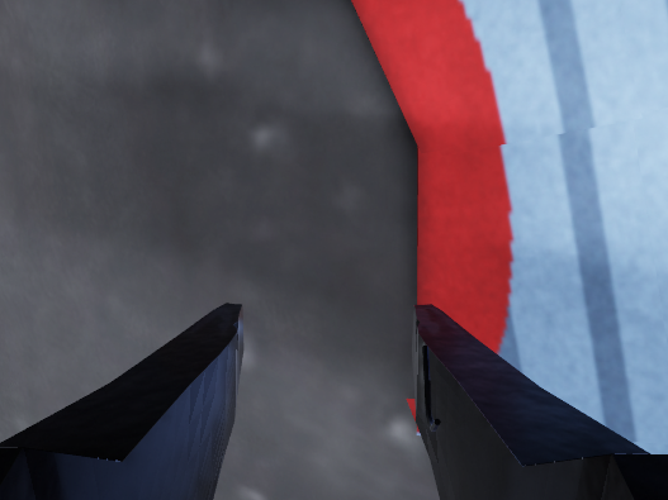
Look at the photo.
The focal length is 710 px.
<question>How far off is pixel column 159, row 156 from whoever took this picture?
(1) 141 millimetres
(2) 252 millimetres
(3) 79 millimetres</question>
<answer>2</answer>
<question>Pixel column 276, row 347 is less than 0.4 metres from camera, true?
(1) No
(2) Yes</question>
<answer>2</answer>
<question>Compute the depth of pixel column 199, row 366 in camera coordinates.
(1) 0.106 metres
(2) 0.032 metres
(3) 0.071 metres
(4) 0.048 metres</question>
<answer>1</answer>
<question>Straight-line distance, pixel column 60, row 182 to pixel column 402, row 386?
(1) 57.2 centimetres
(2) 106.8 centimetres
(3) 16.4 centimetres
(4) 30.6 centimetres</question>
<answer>3</answer>
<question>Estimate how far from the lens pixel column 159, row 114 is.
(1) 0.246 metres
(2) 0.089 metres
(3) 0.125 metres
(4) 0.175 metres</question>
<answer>1</answer>
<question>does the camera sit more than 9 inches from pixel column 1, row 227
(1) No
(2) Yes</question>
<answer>2</answer>
